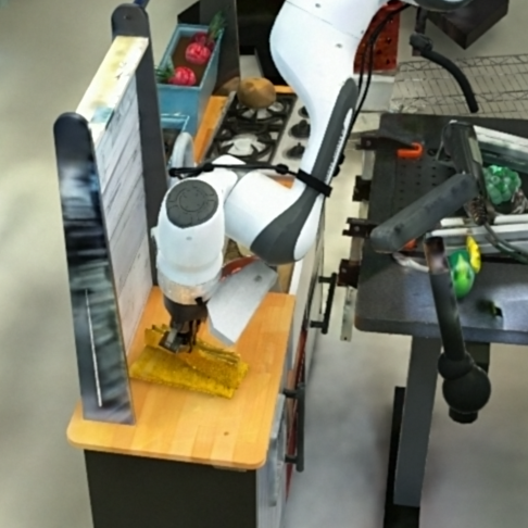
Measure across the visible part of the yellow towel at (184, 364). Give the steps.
Actual size ≈ 16.7 cm
Edge pixels: (143, 348), (238, 387)
Size in the image = √((238 - 143)² + (387 - 348)²) = 103 px
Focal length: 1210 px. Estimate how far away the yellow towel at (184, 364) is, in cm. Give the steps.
Distance = focal length · actual size / size in the image = 1210 · 16.7 / 103 = 196.2 cm
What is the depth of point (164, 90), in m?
2.308
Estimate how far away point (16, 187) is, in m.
3.412
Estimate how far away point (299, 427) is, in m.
2.122
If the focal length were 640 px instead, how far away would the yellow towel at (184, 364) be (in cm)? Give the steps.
Distance = focal length · actual size / size in the image = 640 · 16.7 / 103 = 103.8 cm
